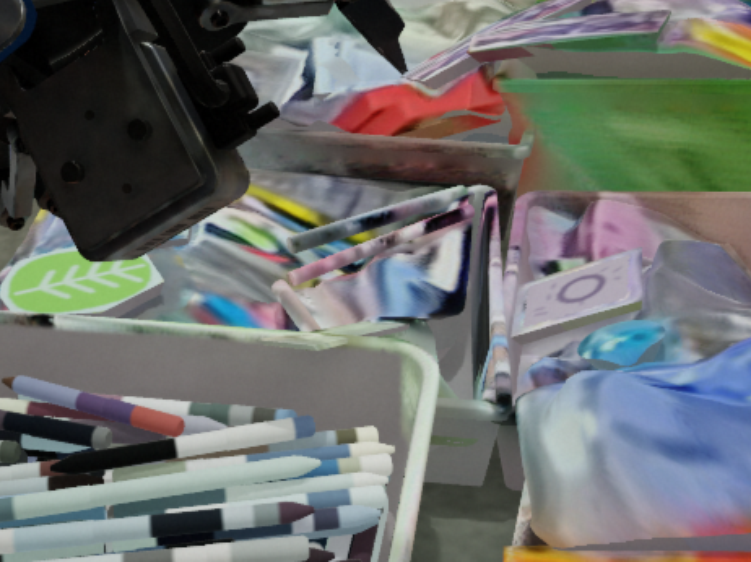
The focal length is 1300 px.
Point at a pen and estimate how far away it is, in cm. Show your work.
Location: (231, 436)
Endpoints: (50, 468), (315, 424)
Size in the image = √((315 − 50)² + (468 − 424)²) = 269 px
Physical size ≈ 11.8 cm
Distance from the camera = focal length × physical size ÷ size in the image = 1300 × 11.8 ÷ 269 = 57.0 cm
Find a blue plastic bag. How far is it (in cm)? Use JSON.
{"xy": [733, 452], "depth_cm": 53.6}
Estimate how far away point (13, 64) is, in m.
0.319
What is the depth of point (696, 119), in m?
0.816
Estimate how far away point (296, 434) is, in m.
0.587
